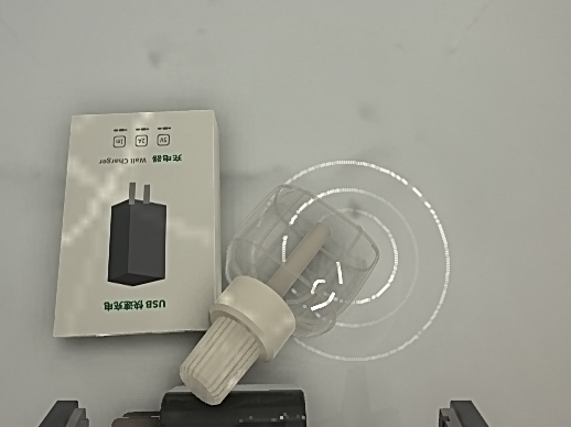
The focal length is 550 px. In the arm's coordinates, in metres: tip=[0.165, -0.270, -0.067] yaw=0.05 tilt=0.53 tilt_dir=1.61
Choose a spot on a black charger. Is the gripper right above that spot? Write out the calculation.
Black charger: pixel (270, 418)
Spot straight below the gripper: (265, 403)
Gap right in the picture ~ 0.002 m
Gap up in the picture ~ -0.004 m
Picture right, in the arm's axes = (cos(yaw), sin(yaw)) = (cos(0.05), sin(0.05)) = (0.999, 0.050)
Picture up, in the arm's axes = (-sin(yaw), cos(yaw)) = (-0.050, 0.999)
Move = gap right * picture right + gap up * picture up = 0.002 * (0.999, 0.050) + (-0.004) * (-0.050, 0.999) = (0.002, -0.004) m
Target = tip + move = (0.165, -0.270) + (0.002, -0.004) = (0.167, -0.274) m
Distance to move = sqrt(0.002**2 + (-0.004)**2) = 0.004 m
Lined up (within 0.02 m)? 0.004 < 0.02, so yes
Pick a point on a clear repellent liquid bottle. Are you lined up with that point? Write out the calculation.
Clear repellent liquid bottle: pixel (277, 241)
Spot straight below the gripper: (265, 403)
Gap right in the picture ~ 0.003 m
Gap up in the picture ~ 0.047 m
Picture right, in the arm's axes = (cos(yaw), sin(yaw)) = (cos(0.05), sin(0.05)) = (0.999, 0.050)
Picture up, in the arm's axes = (-sin(yaw), cos(yaw)) = (-0.050, 0.999)
Move = gap right * picture right + gap up * picture up = 0.003 * (0.999, 0.050) + 0.047 * (-0.050, 0.999) = (0.001, 0.047) m
Target = tip + move = (0.165, -0.270) + (0.001, 0.047) = (0.166, -0.223) m
Distance to move = sqrt(0.001**2 + 0.047**2) = 0.047 m
Lined up (within 0.02 m)? 0.047 >= 0.02, so no
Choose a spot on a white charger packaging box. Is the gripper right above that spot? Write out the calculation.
White charger packaging box: pixel (108, 264)
Spot straight below the gripper: (265, 403)
Gap right in the picture ~ -0.053 m
Gap up in the picture ~ 0.041 m
Picture right, in the arm's axes = (cos(yaw), sin(yaw)) = (cos(0.05), sin(0.05)) = (0.999, 0.050)
Picture up, in the arm's axes = (-sin(yaw), cos(yaw)) = (-0.050, 0.999)
Move = gap right * picture right + gap up * picture up = -0.053 * (0.999, 0.050) + 0.041 * (-0.050, 0.999) = (-0.055, 0.038) m
Target = tip + move = (0.165, -0.270) + (-0.055, 0.038) = (0.110, -0.232) m
Distance to move = sqrt((-0.055)**2 + 0.038**2) = 0.067 m
Lined up (within 0.02 m)? 0.067 >= 0.02, so no
